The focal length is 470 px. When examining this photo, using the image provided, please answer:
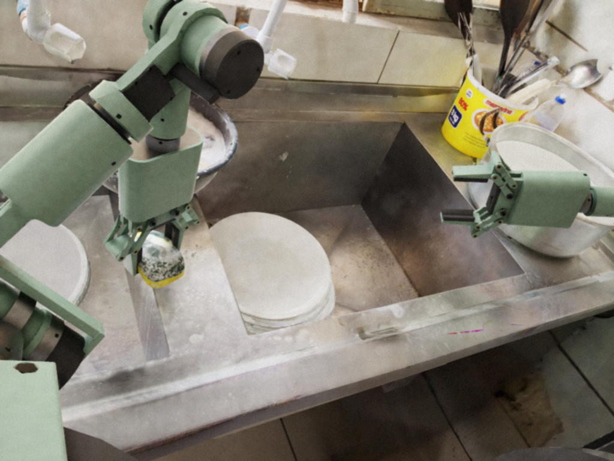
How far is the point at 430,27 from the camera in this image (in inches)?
44.09

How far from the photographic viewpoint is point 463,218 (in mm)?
756

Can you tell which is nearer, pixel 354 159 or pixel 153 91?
pixel 153 91

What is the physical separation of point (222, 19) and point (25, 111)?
1.985ft

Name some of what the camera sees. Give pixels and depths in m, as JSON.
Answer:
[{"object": "clear bottle", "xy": [554, 111], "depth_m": 1.130}, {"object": "metal sink", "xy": [154, 345], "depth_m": 0.711}, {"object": "black serving spoon", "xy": [512, 18], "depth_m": 1.171}, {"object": "steel spoon", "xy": [578, 71], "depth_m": 1.153}, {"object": "white tap knob", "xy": [55, 41], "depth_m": 0.663}]

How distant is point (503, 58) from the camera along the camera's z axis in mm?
1195

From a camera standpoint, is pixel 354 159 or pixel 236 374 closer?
pixel 236 374

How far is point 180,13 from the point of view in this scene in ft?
1.308

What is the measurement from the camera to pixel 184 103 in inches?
19.08

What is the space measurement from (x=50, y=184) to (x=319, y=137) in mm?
834

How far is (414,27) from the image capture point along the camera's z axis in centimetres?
109.5

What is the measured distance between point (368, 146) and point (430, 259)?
1.102ft

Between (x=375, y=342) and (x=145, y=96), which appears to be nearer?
(x=145, y=96)

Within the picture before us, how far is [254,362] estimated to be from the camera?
2.122 ft

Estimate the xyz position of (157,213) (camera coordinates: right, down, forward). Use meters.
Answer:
(-0.180, -0.021, 0.573)

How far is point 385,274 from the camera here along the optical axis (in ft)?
4.191

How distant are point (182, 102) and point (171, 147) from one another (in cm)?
5.9

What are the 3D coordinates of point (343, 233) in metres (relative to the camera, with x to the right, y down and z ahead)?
(0.104, 0.008, 1.339)
